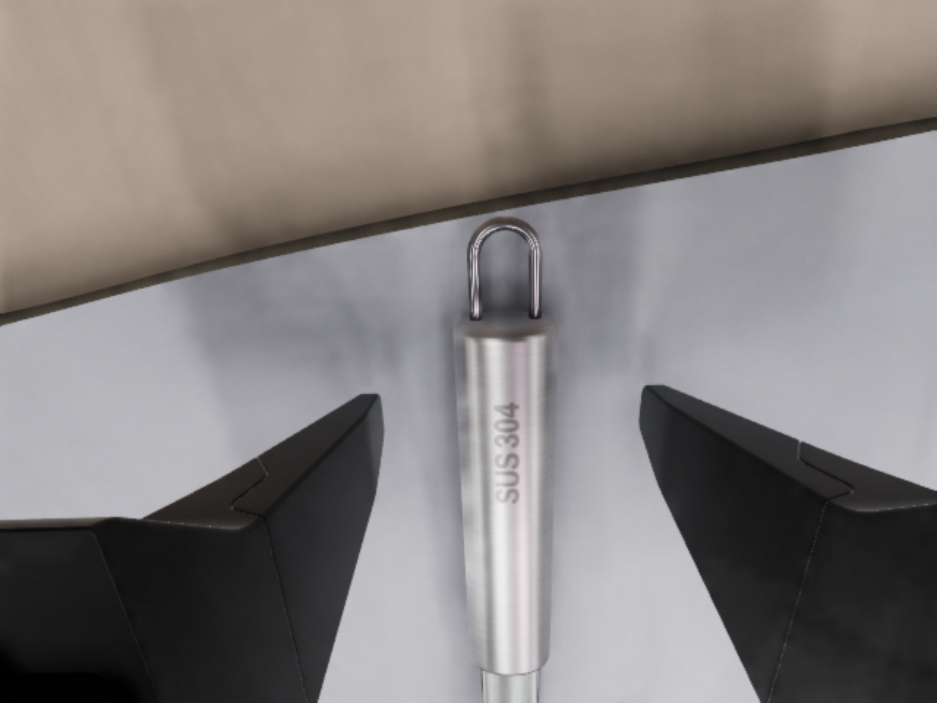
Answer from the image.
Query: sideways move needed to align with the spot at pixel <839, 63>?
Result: right 7.0 centimetres
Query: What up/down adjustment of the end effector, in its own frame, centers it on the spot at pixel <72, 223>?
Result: up 3.5 centimetres
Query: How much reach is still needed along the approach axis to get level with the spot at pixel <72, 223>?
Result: approx. 3.3 centimetres
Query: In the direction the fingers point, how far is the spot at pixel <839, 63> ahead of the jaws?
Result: approx. 2.7 centimetres
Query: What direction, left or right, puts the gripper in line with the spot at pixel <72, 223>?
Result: left
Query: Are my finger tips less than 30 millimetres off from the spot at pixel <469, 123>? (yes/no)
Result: no
